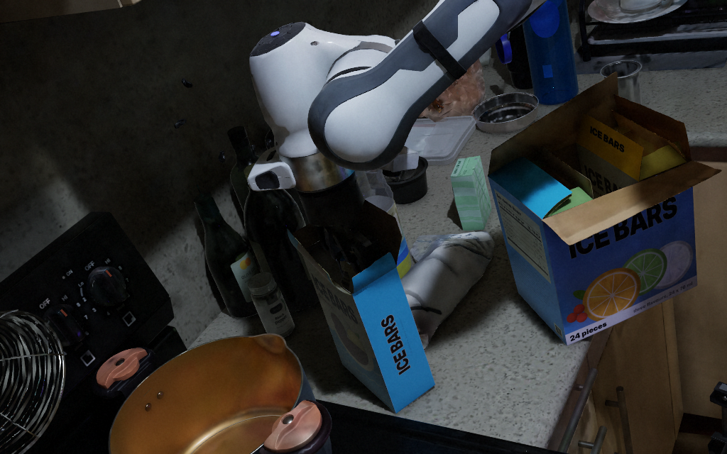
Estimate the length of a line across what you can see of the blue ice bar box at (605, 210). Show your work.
Physical span ≈ 30.1 cm
Edge pixels: (545, 115), (664, 301)
Span in the image = √((664 − 545)² + (301 − 115)²) = 221 px
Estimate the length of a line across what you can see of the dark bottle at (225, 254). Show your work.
Physical span ≈ 7.0 cm
Edge pixels: (207, 263), (247, 245)
Span in the image = √((247 − 207)² + (263 − 245)²) = 44 px
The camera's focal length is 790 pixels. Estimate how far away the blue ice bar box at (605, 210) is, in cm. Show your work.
Depth = focal length × physical span / span in the image = 790 × 30.1 / 221 = 107.6 cm
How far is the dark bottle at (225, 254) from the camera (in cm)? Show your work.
Depth = focal length × physical span / span in the image = 790 × 7.0 / 44 = 125.7 cm
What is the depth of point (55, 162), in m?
1.063
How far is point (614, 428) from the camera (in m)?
1.346
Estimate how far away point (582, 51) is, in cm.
186.2
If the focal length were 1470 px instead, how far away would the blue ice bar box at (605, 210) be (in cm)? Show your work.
Depth = focal length × physical span / span in the image = 1470 × 30.1 / 221 = 200.2 cm
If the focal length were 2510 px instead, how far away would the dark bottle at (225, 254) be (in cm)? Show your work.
Depth = focal length × physical span / span in the image = 2510 × 7.0 / 44 = 399.3 cm
